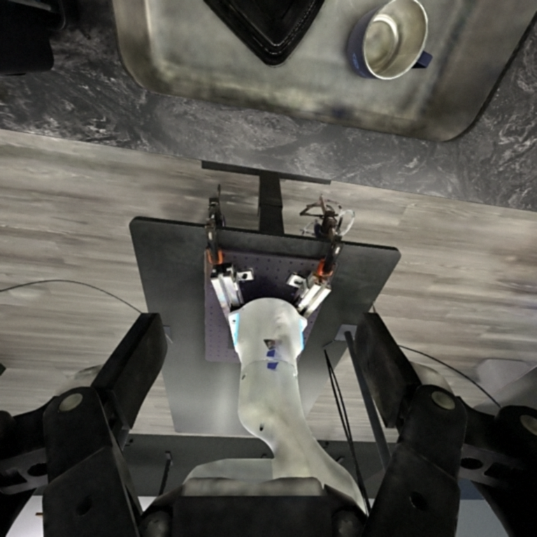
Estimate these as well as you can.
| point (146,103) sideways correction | 17.4 centimeters to the left |
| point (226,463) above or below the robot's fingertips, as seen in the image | below |
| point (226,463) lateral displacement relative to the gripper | 5.5 centimeters to the left |
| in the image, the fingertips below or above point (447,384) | above |
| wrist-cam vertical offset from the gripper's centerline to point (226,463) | 32.7 centimeters down |
